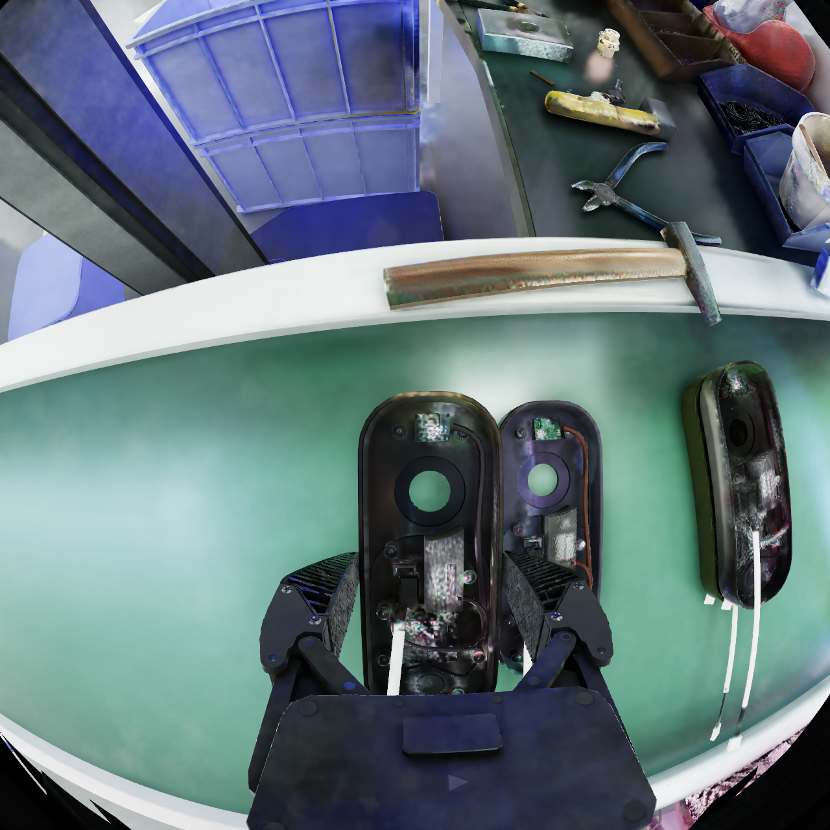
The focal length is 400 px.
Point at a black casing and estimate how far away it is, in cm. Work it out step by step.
Position in the image: (408, 618)
Edges: (358, 543), (503, 543)
Apparent size = 503 - 358 = 145 px
Physical size ≈ 7.1 cm
Depth = focal length * physical size / apparent size = 400 * 7.1 / 145 = 19.6 cm
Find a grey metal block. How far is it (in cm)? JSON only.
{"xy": [524, 29], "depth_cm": 29.1}
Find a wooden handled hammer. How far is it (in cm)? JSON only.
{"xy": [578, 265], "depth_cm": 24.4}
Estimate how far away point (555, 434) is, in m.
0.249
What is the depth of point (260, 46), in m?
0.507
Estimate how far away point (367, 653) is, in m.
0.185
